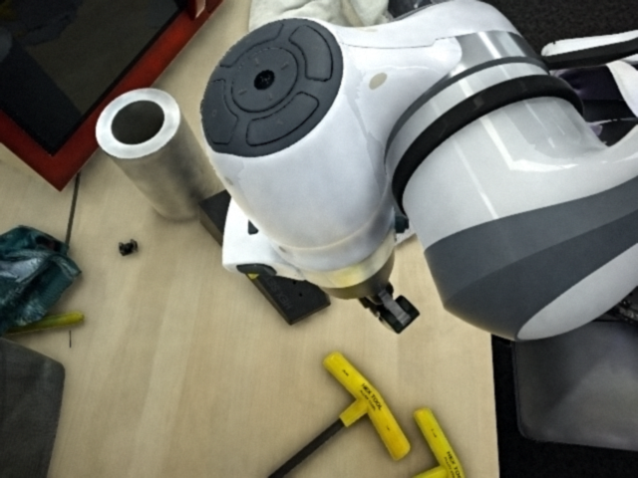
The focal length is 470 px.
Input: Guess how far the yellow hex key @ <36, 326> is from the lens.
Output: 597 millimeters
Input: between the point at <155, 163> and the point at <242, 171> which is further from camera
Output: the point at <155, 163>
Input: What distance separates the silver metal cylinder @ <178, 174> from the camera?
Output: 567 millimeters
